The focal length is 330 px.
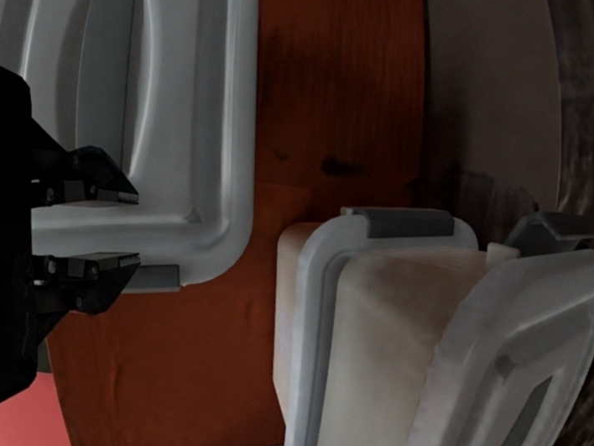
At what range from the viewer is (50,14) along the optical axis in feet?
0.419

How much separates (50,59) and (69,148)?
55 millimetres

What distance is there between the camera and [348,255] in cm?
22.1

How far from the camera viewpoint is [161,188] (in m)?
0.167

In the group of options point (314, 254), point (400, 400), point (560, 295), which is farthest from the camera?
point (314, 254)

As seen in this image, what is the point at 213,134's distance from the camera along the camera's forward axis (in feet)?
0.590

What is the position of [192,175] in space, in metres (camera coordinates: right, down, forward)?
(-0.056, -0.026, 0.173)

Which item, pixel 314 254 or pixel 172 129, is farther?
pixel 314 254

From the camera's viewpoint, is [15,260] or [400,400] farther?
[400,400]

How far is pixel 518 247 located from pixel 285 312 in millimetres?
217

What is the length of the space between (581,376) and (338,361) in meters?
0.176

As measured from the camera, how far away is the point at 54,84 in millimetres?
137

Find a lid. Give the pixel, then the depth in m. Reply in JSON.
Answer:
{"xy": [499, 430], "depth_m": 0.108}

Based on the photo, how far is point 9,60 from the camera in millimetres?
127

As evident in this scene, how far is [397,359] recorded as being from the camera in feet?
0.451

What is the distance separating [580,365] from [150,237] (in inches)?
11.25

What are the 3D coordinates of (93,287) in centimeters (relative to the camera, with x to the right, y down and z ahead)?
(-7.8, 2.4, 11.0)

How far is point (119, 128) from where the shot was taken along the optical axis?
156 mm
